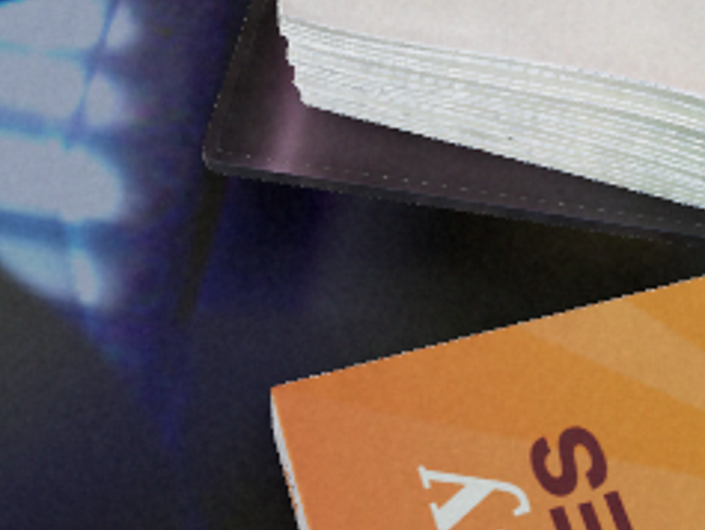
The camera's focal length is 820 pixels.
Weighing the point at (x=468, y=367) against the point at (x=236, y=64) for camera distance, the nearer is the point at (x=468, y=367).
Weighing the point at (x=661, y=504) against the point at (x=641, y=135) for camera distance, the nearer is the point at (x=661, y=504).
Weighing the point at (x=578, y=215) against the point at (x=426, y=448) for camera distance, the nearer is the point at (x=426, y=448).
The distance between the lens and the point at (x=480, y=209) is 31.2 centimeters.
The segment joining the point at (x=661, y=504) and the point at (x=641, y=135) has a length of 12.7 centimeters.
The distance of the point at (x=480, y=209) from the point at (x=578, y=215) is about 3.5 centimeters.
